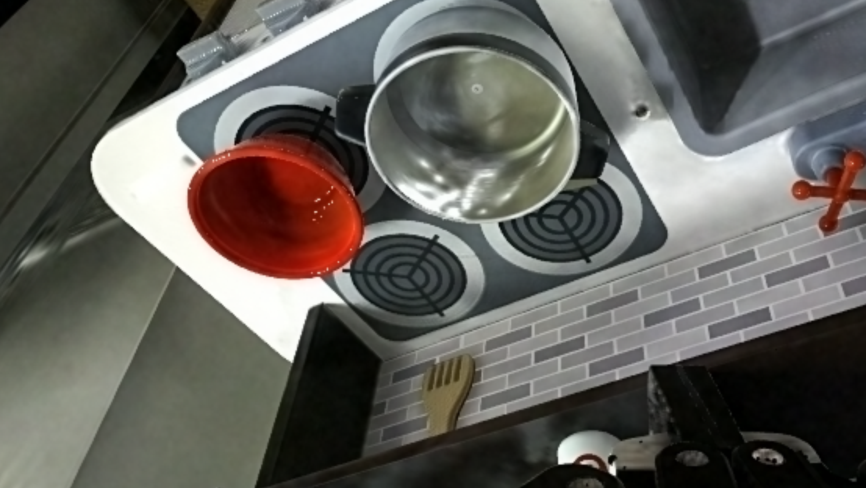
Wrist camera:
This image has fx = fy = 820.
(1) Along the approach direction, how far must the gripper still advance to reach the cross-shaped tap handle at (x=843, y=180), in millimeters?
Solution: Around 326 mm
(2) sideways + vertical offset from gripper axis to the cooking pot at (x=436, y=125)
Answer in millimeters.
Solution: Left: 84 mm, then up: 20 mm
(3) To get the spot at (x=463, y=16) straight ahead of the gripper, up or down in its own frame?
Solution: Up
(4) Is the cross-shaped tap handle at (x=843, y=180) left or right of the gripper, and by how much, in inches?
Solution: Right: 6.5 in
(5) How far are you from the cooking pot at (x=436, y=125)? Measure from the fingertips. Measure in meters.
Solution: Around 0.396 m
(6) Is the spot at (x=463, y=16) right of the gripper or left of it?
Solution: Left
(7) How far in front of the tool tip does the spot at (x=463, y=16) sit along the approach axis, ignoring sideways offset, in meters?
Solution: Around 0.324 m
